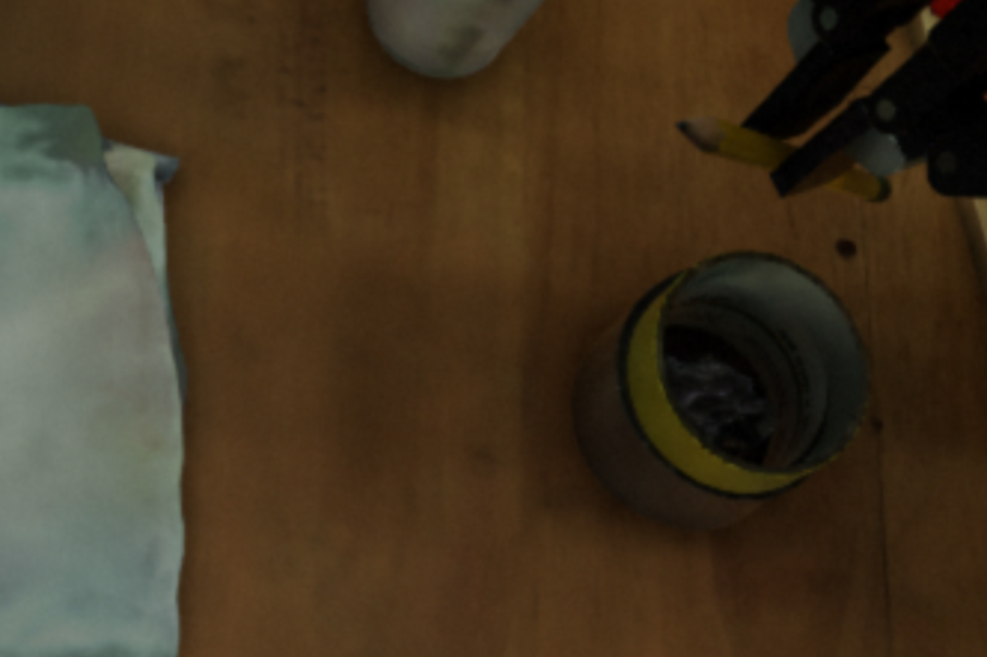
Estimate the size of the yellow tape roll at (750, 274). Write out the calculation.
Actual size ~ 8.2 cm
Edges: (666, 290), (833, 457)
Apparent size = sqrt((833 - 666)**2 + (457 - 290)**2) = 236 px
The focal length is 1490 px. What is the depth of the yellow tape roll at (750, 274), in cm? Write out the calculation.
Depth = focal length * actual size / apparent size = 1490 * 8.2 / 236 = 51.8 cm
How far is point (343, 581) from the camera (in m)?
0.535
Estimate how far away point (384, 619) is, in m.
0.534
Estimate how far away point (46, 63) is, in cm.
56.3
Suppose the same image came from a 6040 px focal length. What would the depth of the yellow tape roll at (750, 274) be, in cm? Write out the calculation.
Depth = focal length * actual size / apparent size = 6040 * 8.2 / 236 = 209.9 cm
